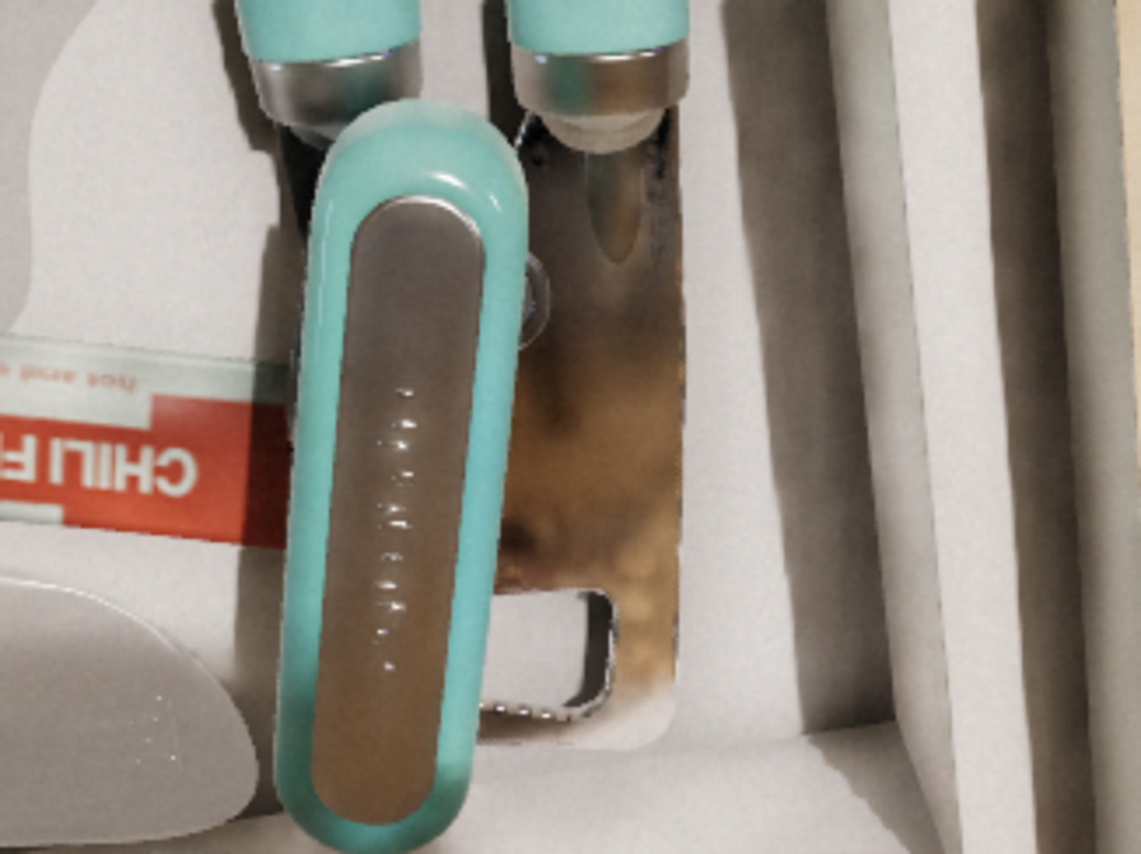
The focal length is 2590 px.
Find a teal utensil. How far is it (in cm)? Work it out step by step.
Position in the image: (456, 337)
Edges: (462, 109), (462, 804)
Size in the image = 804 − 109 = 695 px
Real size ≈ 8.1 cm
Depth = focal length × real size / size in the image = 2590 × 8.1 / 695 = 30.2 cm
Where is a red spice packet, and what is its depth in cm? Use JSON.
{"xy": [78, 449], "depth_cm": 32.8}
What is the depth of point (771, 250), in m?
0.326
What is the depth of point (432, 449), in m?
0.286
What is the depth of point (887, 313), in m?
0.298
